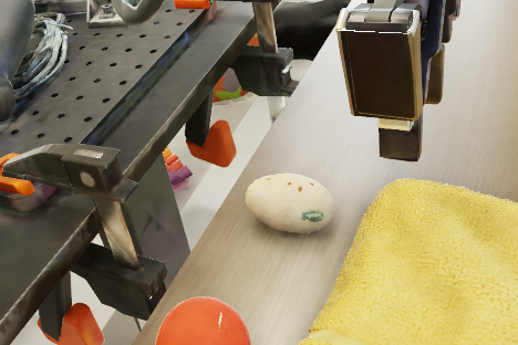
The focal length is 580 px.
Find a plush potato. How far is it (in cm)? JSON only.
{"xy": [302, 198], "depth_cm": 38.3}
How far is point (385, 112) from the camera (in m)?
0.275
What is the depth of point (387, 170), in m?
0.434
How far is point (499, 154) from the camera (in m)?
0.425
